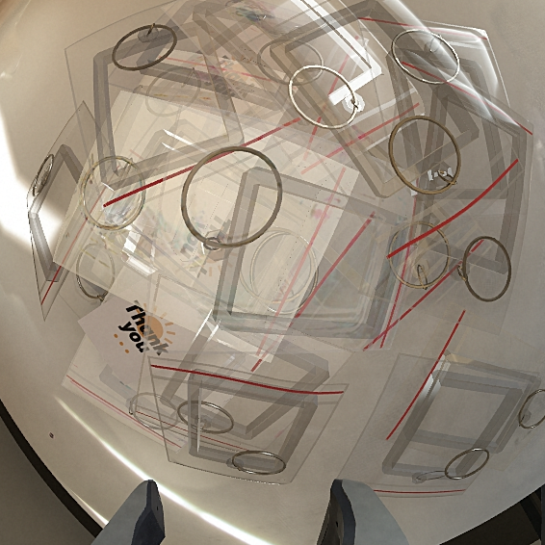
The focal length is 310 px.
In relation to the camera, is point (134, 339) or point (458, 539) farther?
point (458, 539)

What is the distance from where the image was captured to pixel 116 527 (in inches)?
2.57

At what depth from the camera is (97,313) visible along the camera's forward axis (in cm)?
11.2

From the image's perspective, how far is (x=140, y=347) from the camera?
117 millimetres

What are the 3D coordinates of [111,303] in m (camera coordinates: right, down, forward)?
(-0.064, 0.012, 0.111)

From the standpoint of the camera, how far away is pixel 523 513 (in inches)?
32.44

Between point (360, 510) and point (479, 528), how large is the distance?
67.11 inches

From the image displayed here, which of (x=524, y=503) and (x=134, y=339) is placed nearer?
(x=134, y=339)

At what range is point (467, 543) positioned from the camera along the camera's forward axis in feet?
2.927

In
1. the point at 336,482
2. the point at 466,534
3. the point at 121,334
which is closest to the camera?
the point at 336,482

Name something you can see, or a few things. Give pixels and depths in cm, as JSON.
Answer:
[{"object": "bagged keychain", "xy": [268, 449], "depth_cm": 11.2}]

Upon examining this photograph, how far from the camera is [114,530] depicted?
6.4 centimetres

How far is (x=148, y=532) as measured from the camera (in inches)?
2.83

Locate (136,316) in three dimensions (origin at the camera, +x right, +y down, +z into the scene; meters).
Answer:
(-0.053, 0.017, 0.113)

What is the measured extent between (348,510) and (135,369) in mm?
100

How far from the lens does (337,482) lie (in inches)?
2.88

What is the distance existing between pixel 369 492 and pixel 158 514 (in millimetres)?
74
